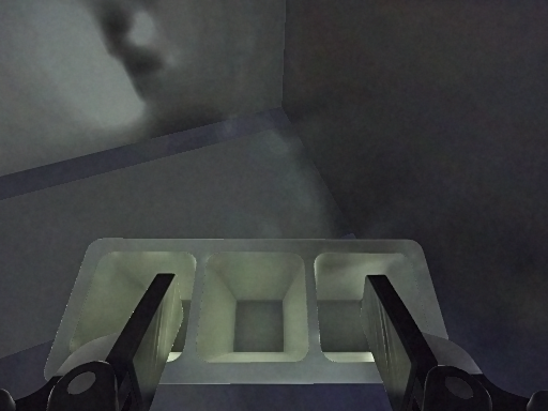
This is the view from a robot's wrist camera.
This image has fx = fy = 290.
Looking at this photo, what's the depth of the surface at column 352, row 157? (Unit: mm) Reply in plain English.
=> The surface at column 352, row 157 is at a depth of 154 mm.
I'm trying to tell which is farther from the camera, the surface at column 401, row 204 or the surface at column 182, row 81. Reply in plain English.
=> When the surface at column 401, row 204 and the surface at column 182, row 81 are compared by camera distance, the farther is the surface at column 182, row 81.
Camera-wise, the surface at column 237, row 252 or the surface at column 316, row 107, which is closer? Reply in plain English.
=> Of the two, the surface at column 237, row 252 and the surface at column 316, row 107, the one nearest the camera is the surface at column 237, row 252.
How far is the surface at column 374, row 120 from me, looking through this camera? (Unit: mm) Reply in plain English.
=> The distance between the lens and the surface at column 374, row 120 is 126 mm.
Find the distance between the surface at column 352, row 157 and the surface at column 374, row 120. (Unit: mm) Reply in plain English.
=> In the real scene, the surface at column 352, row 157 and the surface at column 374, row 120 are separated by 30 mm, point to point.
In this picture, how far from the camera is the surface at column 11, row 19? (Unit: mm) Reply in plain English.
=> The surface at column 11, row 19 is at a depth of 138 mm.
